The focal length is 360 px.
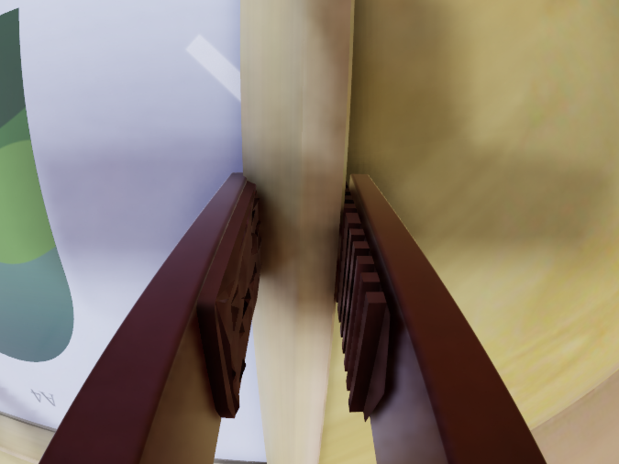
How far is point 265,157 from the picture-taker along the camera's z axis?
64mm

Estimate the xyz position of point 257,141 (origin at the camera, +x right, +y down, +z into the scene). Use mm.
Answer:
(-10, -17, 65)

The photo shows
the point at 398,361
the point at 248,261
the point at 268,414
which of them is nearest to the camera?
the point at 398,361

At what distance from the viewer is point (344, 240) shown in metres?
0.06

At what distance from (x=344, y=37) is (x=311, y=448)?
10.6 cm

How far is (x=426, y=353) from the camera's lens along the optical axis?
0.03 m

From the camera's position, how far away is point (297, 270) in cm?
6.7

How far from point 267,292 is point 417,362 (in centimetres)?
5.2

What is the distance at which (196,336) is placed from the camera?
1.40 inches

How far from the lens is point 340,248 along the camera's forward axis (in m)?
0.07

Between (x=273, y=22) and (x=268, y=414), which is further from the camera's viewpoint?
(x=268, y=414)

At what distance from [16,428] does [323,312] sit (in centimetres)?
17.7

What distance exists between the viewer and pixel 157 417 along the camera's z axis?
0.02 meters

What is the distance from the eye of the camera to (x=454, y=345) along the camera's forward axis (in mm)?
30

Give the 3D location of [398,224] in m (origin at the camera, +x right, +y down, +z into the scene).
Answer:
(0.013, -0.001, 0.053)

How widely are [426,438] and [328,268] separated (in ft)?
0.14

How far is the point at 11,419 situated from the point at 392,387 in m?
0.20

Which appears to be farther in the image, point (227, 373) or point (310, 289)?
point (310, 289)

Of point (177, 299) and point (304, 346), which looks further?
point (304, 346)

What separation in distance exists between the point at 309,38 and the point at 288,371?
7.1cm

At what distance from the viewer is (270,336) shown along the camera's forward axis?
8.3cm

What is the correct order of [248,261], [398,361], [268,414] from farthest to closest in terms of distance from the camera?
[268,414] → [248,261] → [398,361]

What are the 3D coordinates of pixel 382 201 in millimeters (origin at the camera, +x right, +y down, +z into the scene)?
(13, -5, 61)
